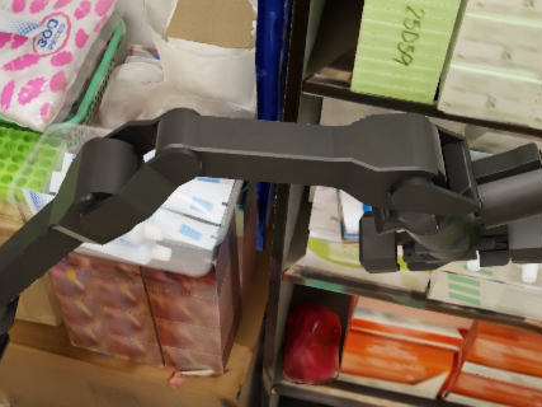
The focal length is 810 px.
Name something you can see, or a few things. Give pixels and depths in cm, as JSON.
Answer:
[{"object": "red pouch", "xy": [320, 352], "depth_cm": 130.7}]

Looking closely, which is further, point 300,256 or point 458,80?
point 300,256

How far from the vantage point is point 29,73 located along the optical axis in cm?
101.0

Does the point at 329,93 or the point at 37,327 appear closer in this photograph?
the point at 329,93

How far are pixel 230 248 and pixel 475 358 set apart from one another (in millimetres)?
423

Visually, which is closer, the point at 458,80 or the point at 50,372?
the point at 458,80

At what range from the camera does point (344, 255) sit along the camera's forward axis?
1.049 metres

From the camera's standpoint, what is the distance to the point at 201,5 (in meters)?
1.058

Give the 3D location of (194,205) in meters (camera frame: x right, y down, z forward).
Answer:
(-0.092, 0.002, 0.982)

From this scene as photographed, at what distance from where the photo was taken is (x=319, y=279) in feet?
3.536

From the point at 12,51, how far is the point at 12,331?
0.462 m

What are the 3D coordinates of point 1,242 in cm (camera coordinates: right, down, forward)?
(-36.0, 5.2, 108.3)

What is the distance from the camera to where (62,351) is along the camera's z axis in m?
1.246

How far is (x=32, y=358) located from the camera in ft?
4.205

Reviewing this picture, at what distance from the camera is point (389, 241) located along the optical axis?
812mm

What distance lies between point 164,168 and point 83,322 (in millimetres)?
611

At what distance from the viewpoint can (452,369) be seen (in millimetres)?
1268

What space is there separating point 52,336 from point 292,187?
521 millimetres
